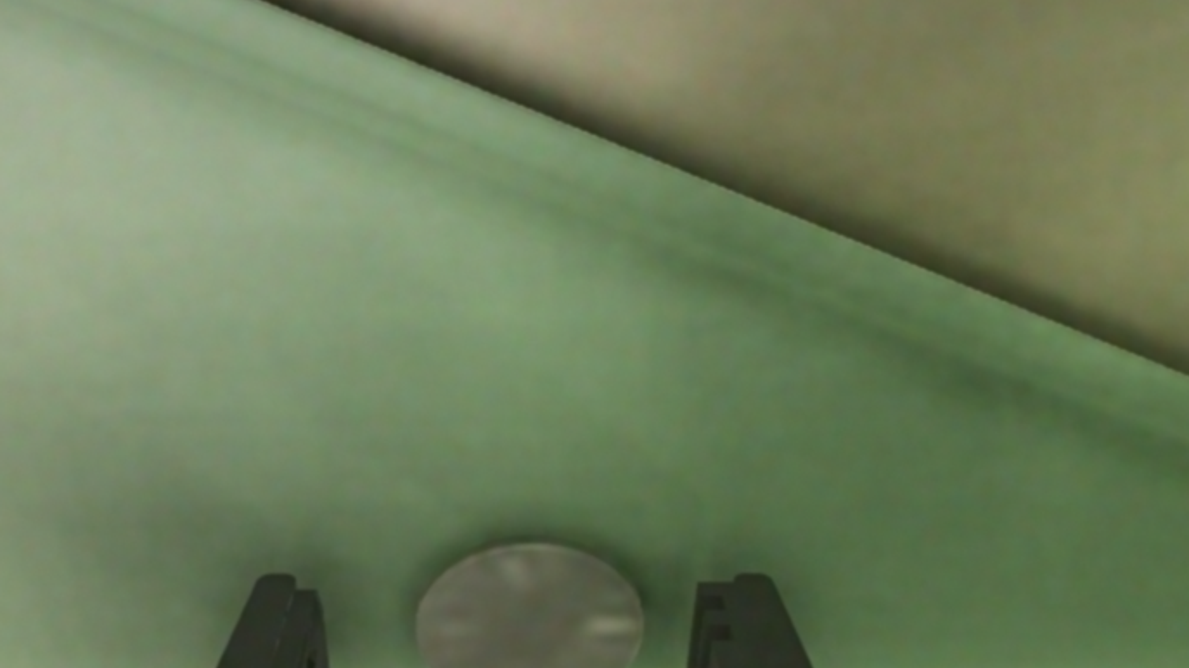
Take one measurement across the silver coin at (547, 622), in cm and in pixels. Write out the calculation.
True span ~ 2.4 cm
Opposite edges: (415, 622), (643, 622)
Apparent span = 643 - 415 = 228 px
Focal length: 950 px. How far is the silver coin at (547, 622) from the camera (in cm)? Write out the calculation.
Distance = focal length * true span / apparent span = 950 * 2.4 / 228 = 10.0 cm
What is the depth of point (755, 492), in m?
0.093
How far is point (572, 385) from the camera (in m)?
0.086
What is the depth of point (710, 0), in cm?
7.1
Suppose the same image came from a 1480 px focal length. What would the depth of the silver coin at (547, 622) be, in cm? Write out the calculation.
Distance = focal length * true span / apparent span = 1480 * 2.4 / 228 = 15.6 cm
